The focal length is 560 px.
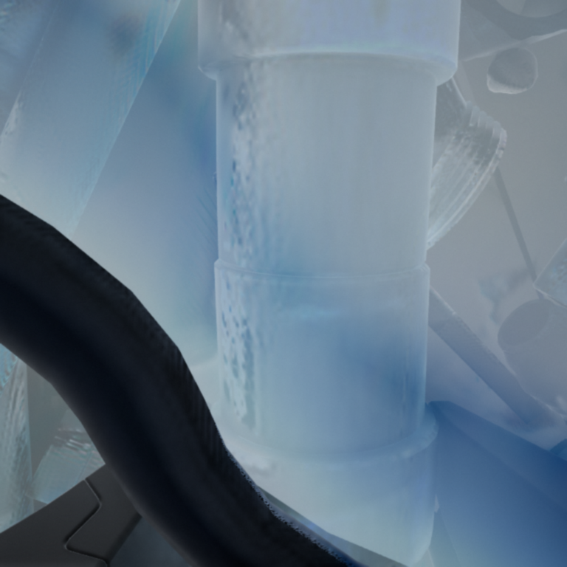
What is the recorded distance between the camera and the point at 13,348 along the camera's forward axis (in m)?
0.03

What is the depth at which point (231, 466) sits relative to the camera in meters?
0.02

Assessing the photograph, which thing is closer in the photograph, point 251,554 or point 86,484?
point 251,554

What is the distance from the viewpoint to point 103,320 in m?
0.02

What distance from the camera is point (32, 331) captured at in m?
0.02

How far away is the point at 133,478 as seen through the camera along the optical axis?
24 mm

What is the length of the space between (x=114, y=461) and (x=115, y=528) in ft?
0.14

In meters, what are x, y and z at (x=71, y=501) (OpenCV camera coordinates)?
(-0.025, 0.026, 0.066)

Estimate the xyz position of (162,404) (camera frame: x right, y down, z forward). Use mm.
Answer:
(-4, 4, 20)

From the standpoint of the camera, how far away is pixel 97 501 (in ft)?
0.22

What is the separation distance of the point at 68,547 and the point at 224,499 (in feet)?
0.15

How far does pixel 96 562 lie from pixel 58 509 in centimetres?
1.3

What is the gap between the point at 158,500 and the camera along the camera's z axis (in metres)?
0.02

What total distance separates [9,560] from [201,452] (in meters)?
0.05

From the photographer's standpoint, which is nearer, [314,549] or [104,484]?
[314,549]

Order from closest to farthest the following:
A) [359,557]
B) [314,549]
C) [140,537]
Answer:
[314,549] < [140,537] < [359,557]

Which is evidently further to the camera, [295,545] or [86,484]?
[86,484]

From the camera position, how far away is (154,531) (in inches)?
2.69

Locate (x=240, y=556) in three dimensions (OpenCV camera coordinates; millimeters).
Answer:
(-2, 10, 21)

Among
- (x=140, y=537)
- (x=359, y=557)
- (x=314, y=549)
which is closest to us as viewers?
(x=314, y=549)

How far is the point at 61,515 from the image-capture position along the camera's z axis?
0.06 metres

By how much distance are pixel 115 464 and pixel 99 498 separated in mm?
48
